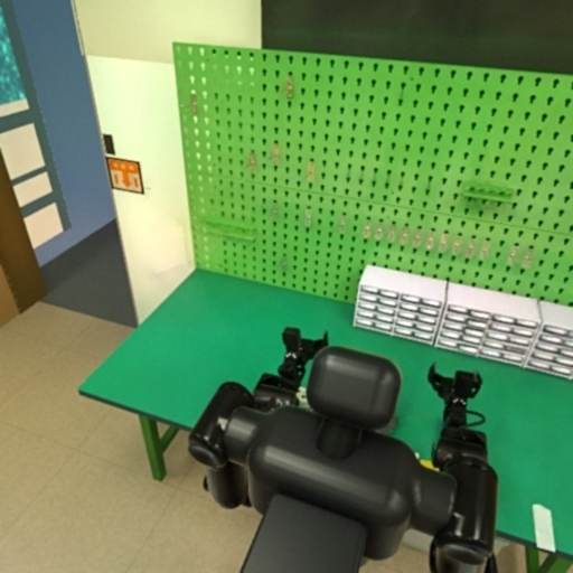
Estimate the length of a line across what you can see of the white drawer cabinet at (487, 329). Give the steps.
True size ≈ 26.0 cm
Opposite edges: (481, 356), (496, 292)
Size in the image = √((496 − 481)² + (356 − 292)²) = 66 px
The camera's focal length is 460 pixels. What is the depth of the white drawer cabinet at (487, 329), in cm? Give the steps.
Distance from the camera = focal length × true size ÷ size in the image = 460 × 26.0 ÷ 66 = 181.2 cm
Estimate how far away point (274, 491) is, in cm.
75.2
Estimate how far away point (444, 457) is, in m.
1.126
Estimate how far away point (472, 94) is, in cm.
147.7
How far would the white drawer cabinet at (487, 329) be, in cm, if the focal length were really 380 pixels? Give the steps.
Distance from the camera = focal length × true size ÷ size in the image = 380 × 26.0 ÷ 66 = 149.7 cm
